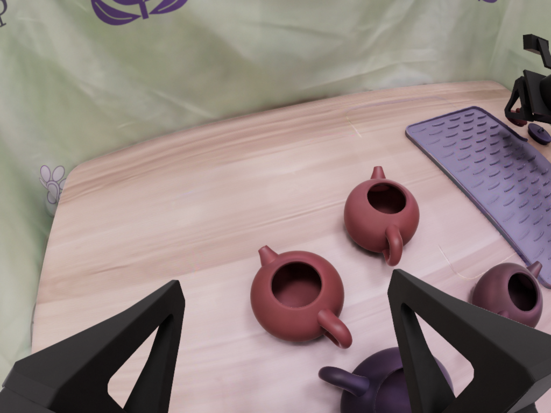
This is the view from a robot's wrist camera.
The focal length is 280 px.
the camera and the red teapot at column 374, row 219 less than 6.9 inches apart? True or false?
False.
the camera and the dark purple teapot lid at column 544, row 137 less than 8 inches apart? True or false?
False.
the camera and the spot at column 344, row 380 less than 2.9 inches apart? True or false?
False.
